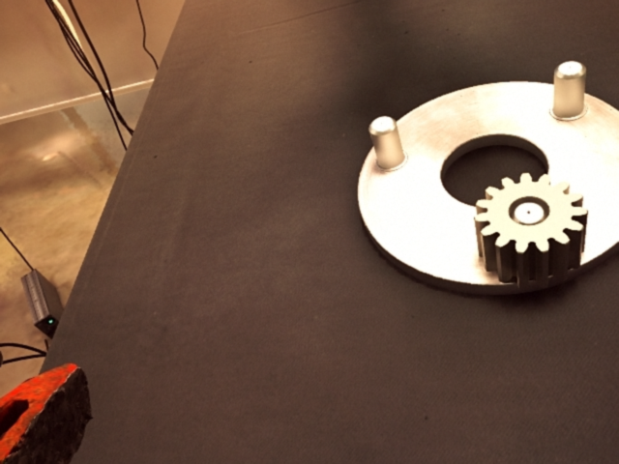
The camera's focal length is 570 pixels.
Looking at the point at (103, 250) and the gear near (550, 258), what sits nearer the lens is the gear near (550, 258).
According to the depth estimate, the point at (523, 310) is 24 cm from the camera.
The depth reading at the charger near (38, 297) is 156 cm.
